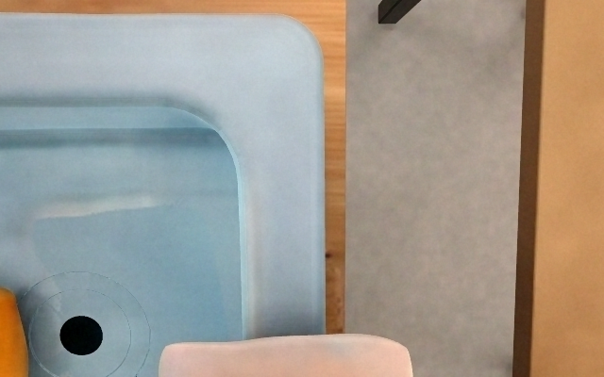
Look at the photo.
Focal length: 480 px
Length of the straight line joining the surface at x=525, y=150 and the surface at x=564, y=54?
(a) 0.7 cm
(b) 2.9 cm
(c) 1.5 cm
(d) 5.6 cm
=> d
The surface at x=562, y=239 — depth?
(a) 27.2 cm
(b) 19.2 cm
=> a
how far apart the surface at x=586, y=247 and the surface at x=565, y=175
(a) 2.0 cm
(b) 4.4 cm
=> b
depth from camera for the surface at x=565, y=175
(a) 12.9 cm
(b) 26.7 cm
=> b
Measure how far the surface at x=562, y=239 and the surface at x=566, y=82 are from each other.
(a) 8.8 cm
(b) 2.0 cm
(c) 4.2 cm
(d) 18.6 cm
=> a
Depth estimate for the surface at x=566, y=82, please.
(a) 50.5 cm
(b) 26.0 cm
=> b
